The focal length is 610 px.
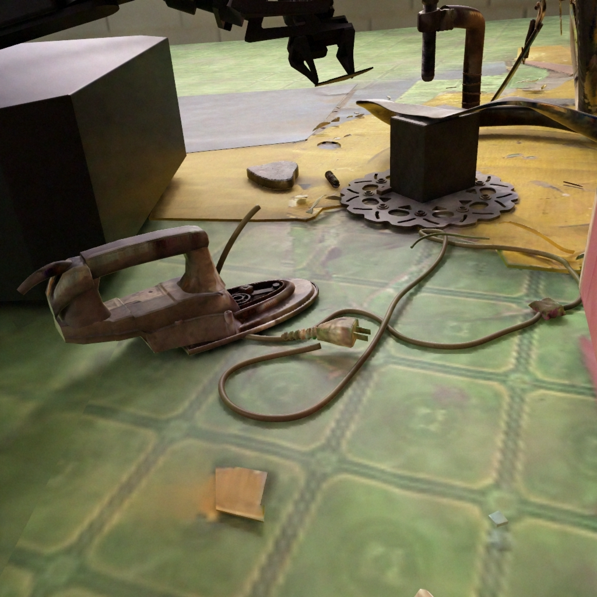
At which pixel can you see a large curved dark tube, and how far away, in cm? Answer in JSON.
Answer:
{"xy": [504, 115], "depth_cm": 124.7}

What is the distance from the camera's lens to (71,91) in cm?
65.1

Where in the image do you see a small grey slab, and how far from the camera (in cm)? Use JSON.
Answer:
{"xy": [285, 172], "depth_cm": 108.8}

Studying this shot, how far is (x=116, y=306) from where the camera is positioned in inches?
24.76

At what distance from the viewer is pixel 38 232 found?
26.00 inches

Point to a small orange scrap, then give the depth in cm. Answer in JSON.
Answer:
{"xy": [250, 484], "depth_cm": 47.8}

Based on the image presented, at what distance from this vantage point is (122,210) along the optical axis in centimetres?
78.4

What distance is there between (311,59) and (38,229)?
0.59 metres

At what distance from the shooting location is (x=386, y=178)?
3.546 feet

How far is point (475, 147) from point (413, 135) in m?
0.12

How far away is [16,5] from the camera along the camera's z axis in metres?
0.56

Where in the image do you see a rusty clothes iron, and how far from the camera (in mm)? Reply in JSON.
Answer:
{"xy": [171, 319], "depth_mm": 631}

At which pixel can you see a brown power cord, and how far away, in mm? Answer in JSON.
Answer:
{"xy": [329, 330], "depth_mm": 615}

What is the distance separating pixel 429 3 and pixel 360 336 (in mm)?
520

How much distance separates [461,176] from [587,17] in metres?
0.36

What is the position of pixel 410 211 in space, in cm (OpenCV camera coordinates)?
(17.1, -13.3, 93.0)

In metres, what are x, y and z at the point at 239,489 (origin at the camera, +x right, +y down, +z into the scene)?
(-0.046, 0.149, 0.474)

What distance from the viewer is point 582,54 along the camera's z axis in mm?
1070

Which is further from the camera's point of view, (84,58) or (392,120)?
(392,120)

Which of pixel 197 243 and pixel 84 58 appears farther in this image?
pixel 84 58

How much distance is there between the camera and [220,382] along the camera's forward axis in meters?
0.59

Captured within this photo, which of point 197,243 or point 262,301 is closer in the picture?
point 197,243
